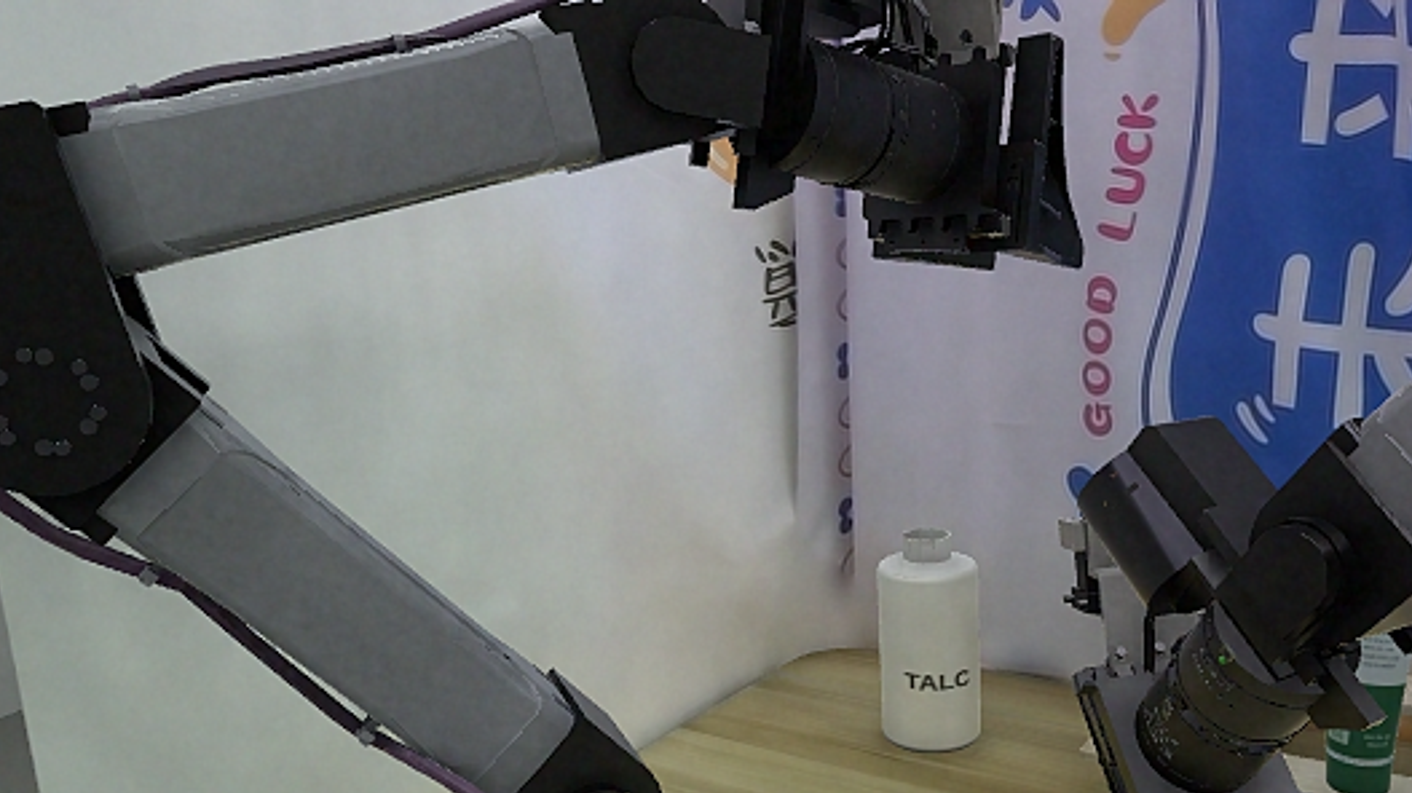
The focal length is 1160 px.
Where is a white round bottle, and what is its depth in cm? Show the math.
Position in the image: (941, 684)
Opposite edges: (925, 528), (933, 752)
Size in pixels = sqrt((933 - 925)**2 + (752 - 528)**2) = 224 px
Physical size ~ 15.5 cm
Depth = focal length * physical size / size in pixels = 1160 * 15.5 / 224 = 80.3 cm
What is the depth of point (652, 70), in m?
0.44
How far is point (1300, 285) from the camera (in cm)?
74.8
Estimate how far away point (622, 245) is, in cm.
78.6
